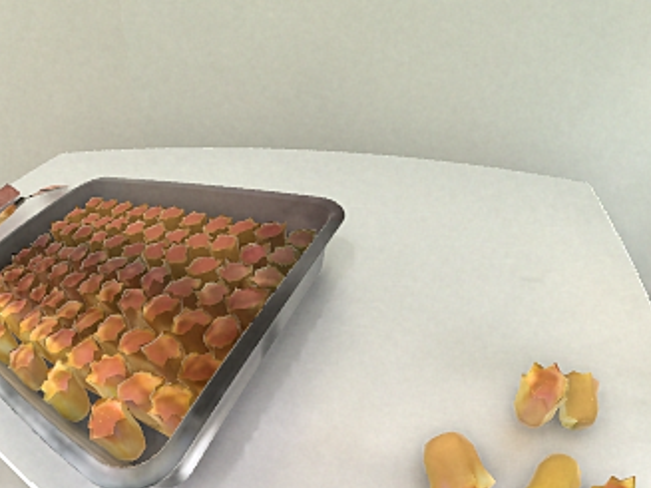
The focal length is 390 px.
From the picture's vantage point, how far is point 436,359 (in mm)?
257

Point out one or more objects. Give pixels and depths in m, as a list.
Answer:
- gray tray (172, 455): 0.151 m
- dumpling (446, 457): 0.171 m

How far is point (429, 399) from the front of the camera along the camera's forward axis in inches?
9.04

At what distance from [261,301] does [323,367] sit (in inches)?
2.48

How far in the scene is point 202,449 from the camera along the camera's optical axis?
7.83 inches

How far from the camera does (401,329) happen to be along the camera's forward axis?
0.285 metres

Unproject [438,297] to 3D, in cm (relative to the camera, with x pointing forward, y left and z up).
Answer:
(31.1, -9.5, -4.5)

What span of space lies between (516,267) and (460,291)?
0.071 meters

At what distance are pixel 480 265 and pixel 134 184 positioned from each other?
40.5 centimetres

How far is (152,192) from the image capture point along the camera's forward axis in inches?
16.77

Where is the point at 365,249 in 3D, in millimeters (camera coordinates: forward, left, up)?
(377, -39, -6)

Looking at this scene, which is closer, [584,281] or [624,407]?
[624,407]

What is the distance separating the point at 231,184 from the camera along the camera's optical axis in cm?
53.8

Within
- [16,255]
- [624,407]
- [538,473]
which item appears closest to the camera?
[538,473]

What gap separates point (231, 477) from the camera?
0.636 ft

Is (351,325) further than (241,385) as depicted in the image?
Yes

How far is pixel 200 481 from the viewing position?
0.191m

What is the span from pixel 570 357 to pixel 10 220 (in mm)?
826
